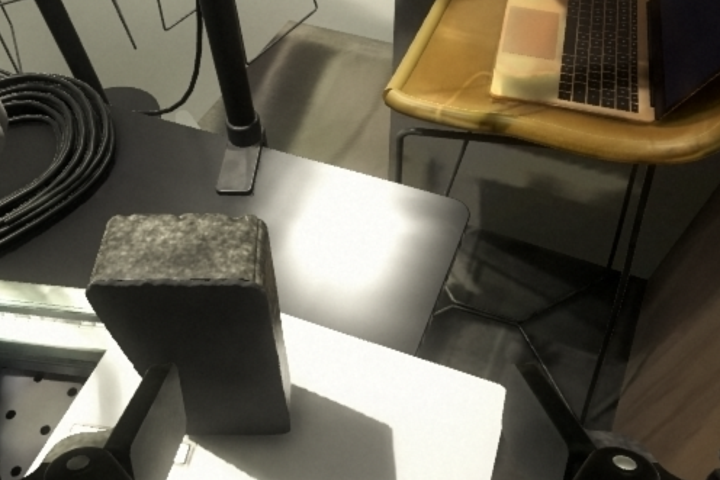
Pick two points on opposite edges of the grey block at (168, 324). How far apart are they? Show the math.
Real size ≈ 5.8 cm
Edge pixels: (106, 326), (281, 323)
Size in the image = √((281 - 106)² + (326 - 323)²) = 175 px
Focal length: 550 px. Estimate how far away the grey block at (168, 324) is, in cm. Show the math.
Depth = focal length · real size / size in the image = 550 · 5.8 / 175 = 18.2 cm
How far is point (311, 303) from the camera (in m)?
0.37
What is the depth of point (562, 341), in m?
1.38
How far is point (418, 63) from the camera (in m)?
0.81
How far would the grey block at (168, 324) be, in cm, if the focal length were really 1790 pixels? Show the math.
Depth = focal length · real size / size in the image = 1790 · 5.8 / 175 = 59.3 cm
